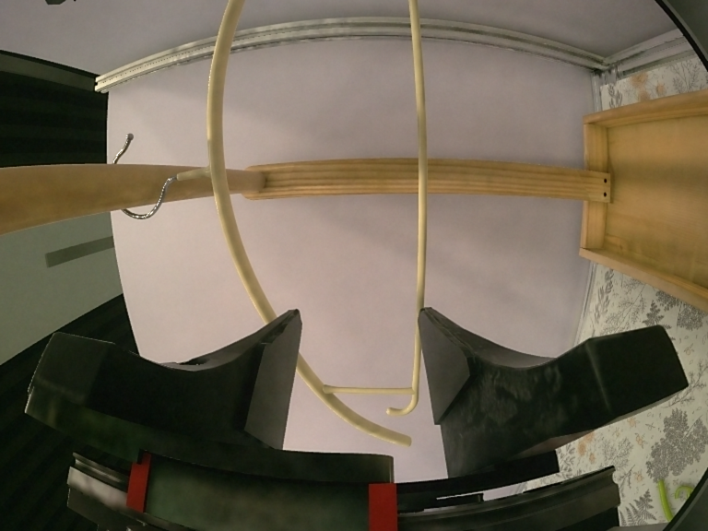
Can you tell if the spot at pixel (119,198) is closer to the camera than the cream hanger near (343,413)?
[A] No
[B] Yes
B
For this image, determine the depth of the spot at pixel (618,148).
[A] 50.6 cm
[B] 35.3 cm
B
Depth to the spot at pixel (634,468), please.
[A] 66.0 cm
[B] 42.3 cm
[C] 27.2 cm
C
Tell me the distance between the camera and the spot at pixel (323,211).
[A] 157.7 cm
[B] 284.6 cm
[C] 48.4 cm
[D] 87.4 cm
C
